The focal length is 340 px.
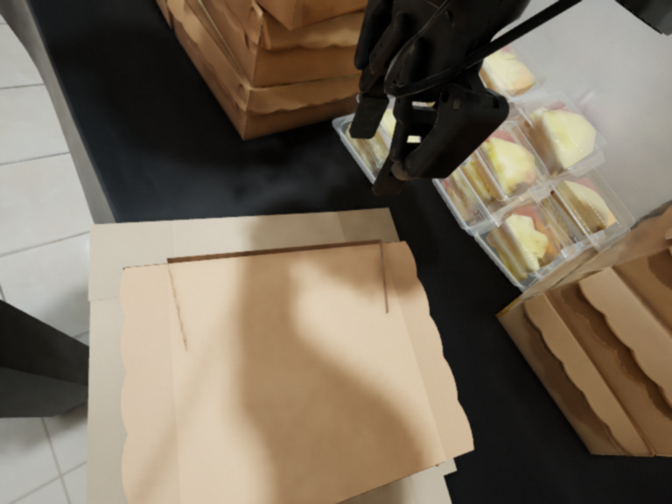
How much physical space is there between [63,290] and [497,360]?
3.992ft

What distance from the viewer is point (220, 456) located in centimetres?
25.5

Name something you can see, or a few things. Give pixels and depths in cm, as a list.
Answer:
- flat cardboard box (290, 340): 30.5 cm
- clear plastic food container (537, 239): 47.3 cm
- brown cardboard box (598, 402): 41.3 cm

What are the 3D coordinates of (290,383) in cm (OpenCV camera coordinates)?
(-3.9, 11.1, 29.0)

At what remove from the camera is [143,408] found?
0.829ft

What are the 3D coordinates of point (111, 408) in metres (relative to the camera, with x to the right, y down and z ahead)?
(-0.205, 0.143, 0.315)

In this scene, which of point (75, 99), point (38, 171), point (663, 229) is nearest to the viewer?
point (663, 229)

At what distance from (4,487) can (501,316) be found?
4.002ft

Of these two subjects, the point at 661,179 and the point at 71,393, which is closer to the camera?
the point at 661,179

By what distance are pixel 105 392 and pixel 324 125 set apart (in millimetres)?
445

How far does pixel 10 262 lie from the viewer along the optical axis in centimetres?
105.0

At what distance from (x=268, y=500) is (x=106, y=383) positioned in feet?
0.62

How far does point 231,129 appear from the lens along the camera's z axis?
0.49 meters

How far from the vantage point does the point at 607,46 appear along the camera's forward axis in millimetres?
469

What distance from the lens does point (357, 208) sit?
49.7 centimetres

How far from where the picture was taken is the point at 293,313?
31.5 centimetres

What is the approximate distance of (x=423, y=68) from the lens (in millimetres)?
191

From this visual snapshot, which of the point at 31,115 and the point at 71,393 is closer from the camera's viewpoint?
the point at 71,393
